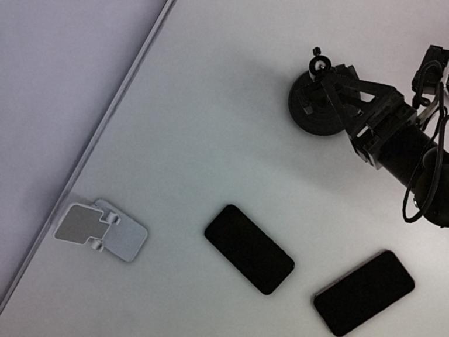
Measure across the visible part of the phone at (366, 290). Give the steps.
Physical size ≈ 14.6 cm
Edge pixels: (323, 319), (404, 266)
Size in the image = √((404 - 323)² + (319 - 266)²) = 97 px
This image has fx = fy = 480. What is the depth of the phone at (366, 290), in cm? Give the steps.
Distance from the camera = focal length × physical size / size in the image = 480 × 14.6 / 97 = 72.2 cm
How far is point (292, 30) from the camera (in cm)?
79.3
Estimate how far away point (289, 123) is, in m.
0.779
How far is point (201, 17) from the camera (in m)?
0.829
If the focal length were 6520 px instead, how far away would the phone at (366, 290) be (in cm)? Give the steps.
Distance from the camera = focal length × physical size / size in the image = 6520 × 14.6 / 97 = 981.4 cm
